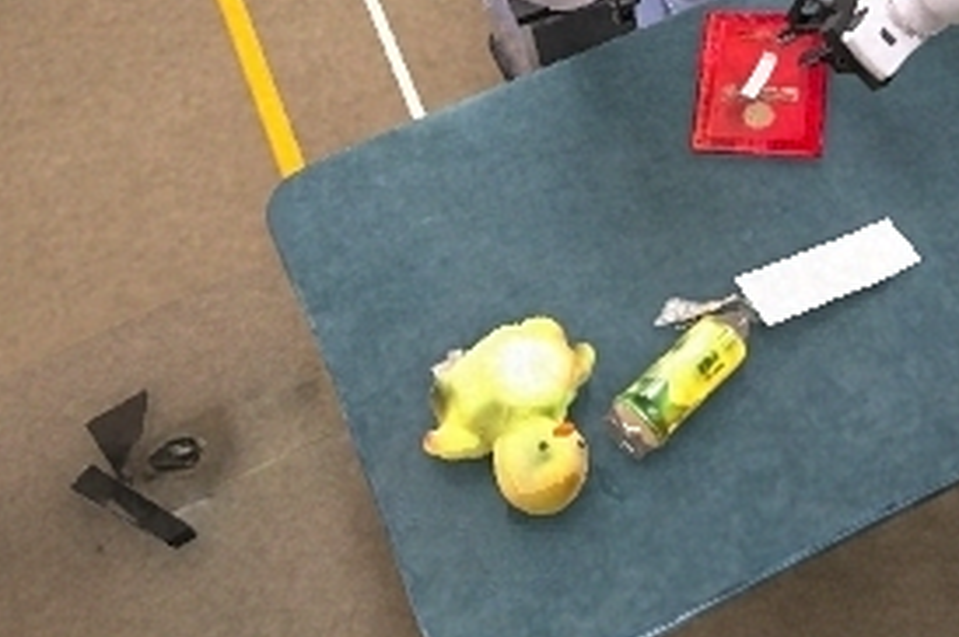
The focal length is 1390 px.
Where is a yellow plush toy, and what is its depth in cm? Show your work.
Position in the image: (533, 362)
Edges: (503, 493), (514, 325)
Size in the image = sqrt((514 - 503)^2 + (493 - 325)^2) = 168 px
True size: about 17.3 cm
Distance = focal length * true size / size in the image = 1390 * 17.3 / 168 = 143.1 cm
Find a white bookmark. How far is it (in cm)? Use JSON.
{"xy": [873, 250], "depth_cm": 156.2}
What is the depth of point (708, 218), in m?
1.615
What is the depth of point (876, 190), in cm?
161.7
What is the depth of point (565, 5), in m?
1.787
